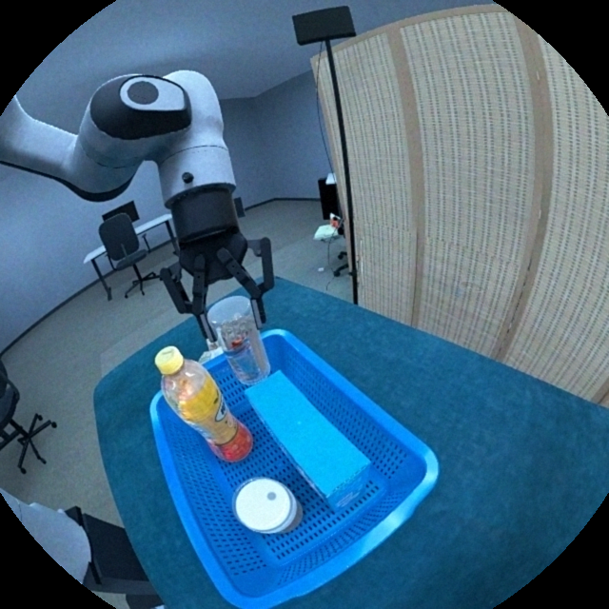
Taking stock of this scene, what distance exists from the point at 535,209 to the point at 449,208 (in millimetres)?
344

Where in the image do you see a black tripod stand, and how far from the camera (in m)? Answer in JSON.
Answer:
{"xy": [317, 25], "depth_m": 0.469}

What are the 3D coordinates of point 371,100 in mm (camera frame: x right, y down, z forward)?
(286, -871, 771)

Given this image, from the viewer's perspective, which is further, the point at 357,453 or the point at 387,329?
the point at 387,329

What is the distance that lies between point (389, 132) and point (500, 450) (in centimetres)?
109.6

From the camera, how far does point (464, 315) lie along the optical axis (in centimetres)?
92.9

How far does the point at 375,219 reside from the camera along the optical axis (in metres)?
1.149

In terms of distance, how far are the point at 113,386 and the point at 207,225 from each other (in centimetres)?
57.1

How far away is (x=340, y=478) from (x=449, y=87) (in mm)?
1052

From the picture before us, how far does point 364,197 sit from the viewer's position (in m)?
1.130

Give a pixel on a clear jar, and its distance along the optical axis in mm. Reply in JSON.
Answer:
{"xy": [244, 353], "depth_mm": 285}

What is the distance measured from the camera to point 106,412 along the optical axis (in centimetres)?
42.1

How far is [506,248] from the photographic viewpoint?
0.647 metres

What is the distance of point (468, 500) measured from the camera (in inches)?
8.23

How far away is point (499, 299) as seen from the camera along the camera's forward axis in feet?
2.457

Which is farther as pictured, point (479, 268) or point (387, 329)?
point (479, 268)

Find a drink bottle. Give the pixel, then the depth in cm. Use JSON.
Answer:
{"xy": [209, 421], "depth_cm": 26.1}

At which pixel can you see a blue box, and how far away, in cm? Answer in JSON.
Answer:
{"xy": [294, 410], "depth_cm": 25.1}

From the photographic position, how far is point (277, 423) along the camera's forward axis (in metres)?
0.239

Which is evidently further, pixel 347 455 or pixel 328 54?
pixel 328 54

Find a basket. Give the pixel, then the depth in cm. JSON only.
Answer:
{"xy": [418, 459], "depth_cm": 21.0}

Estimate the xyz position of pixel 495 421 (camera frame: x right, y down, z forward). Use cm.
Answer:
(31.9, 19.5, 29.2)
